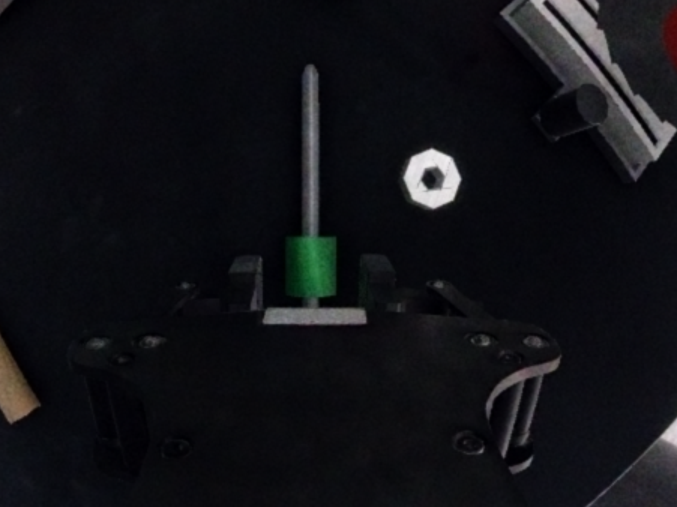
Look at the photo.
In camera coordinates, the rod at <312, 255> has a depth of 6.6 inches.
From the point at <282, 284> to the large blade at <662, 12> it is 6.9 inches.
Taking depth into account, the point at <569, 377> and the spacer at <442, 171> are 4.7 inches apart.
Measured in 3D, the distance from the point at <634, 312> to the rod at <312, 255> is 6.6 inches.
In terms of distance to the camera, between the large blade at <662, 12> and the point at <620, 189> the larger belongs to the point at <620, 189>.
In camera coordinates, the spacer at <442, 171> has a depth of 7.0 inches.
